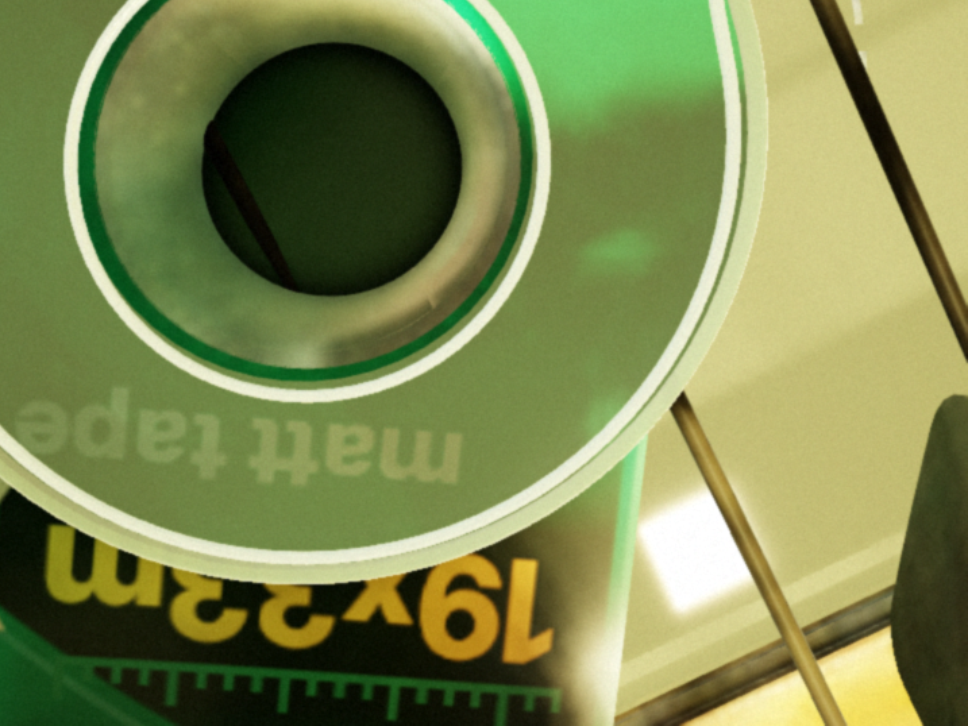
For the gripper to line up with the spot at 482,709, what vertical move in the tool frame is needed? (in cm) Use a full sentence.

To line the gripper up with the spot at 482,709 in its own frame, it must move 3.5 cm down.

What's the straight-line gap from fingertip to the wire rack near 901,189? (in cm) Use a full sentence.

The distance from the fingertips to the wire rack near 901,189 is 5.3 cm.

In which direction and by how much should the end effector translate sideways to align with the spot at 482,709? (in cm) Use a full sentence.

In the left-right direction, the spot at 482,709 is displaced from the claw by 0.8 cm right.

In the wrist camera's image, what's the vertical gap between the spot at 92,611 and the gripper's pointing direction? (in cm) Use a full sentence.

The TCP, moving up or down in the tool frame to center on the spot at 92,611, needs to go 2.5 cm down.

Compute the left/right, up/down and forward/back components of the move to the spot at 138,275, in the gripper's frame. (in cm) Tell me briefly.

You'd move 1.7 cm left, 1.1 cm up and 0.6 cm forward.

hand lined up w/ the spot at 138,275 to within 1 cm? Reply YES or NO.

NO

